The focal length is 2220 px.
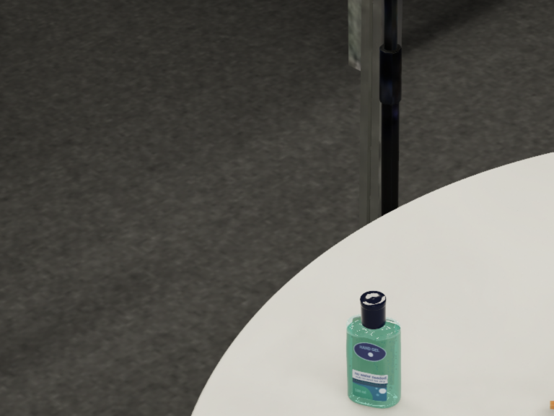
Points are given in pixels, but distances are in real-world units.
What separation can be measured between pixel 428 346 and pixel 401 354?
2.9 centimetres

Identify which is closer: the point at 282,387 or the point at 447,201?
the point at 282,387

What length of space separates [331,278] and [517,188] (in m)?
0.251

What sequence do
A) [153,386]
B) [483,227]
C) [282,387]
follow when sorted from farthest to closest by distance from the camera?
1. [153,386]
2. [483,227]
3. [282,387]

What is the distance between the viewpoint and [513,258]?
7.322ft

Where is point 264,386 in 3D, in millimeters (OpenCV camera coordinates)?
(-12, 167, 2074)

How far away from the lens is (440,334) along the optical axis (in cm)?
213.3

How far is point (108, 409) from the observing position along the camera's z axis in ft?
10.523

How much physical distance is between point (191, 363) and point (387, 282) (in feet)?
3.684

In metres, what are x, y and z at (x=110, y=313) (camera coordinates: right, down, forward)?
(-0.254, 0.160, 3.399)

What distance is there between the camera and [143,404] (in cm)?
321.5

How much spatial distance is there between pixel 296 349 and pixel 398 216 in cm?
24.5

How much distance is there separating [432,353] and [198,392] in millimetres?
1163

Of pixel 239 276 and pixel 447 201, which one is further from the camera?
pixel 239 276

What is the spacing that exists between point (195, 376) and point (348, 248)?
104.9 cm

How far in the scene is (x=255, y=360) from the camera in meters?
2.108

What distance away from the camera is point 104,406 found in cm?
321.3

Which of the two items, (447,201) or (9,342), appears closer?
(447,201)

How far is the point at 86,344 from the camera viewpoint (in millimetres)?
3335

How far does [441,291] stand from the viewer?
86.22 inches

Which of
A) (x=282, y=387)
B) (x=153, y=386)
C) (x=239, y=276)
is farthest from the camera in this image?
(x=239, y=276)

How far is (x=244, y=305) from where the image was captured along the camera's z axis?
3405mm

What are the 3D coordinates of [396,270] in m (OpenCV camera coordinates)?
(0.119, 0.062, 2.221)
